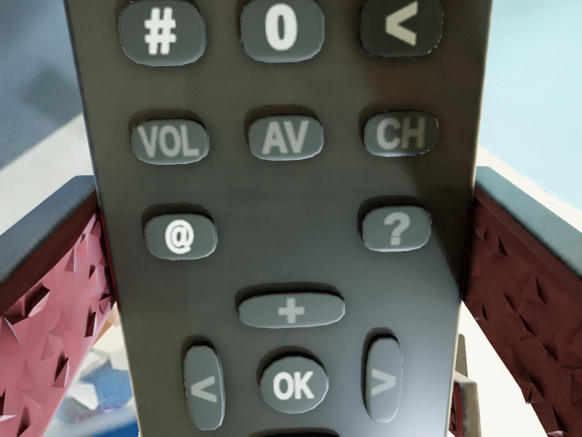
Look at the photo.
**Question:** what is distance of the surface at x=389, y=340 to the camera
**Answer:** about 62 mm

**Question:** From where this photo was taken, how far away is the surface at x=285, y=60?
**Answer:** about 51 mm

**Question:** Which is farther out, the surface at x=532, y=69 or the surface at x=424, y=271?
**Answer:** the surface at x=532, y=69

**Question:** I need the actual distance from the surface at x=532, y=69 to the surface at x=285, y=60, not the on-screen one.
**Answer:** about 355 mm

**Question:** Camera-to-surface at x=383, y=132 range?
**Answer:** about 54 mm

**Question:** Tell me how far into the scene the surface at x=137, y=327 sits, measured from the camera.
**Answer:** about 62 mm

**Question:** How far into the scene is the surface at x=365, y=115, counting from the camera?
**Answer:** about 54 mm

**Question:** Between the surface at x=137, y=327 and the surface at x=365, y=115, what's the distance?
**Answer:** about 45 mm

